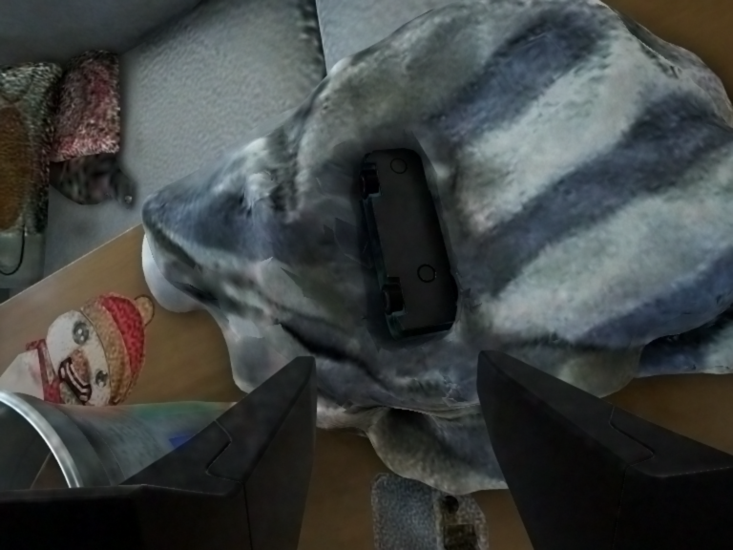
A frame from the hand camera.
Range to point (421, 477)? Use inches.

7

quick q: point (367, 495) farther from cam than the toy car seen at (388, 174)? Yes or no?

yes

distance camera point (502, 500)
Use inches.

8

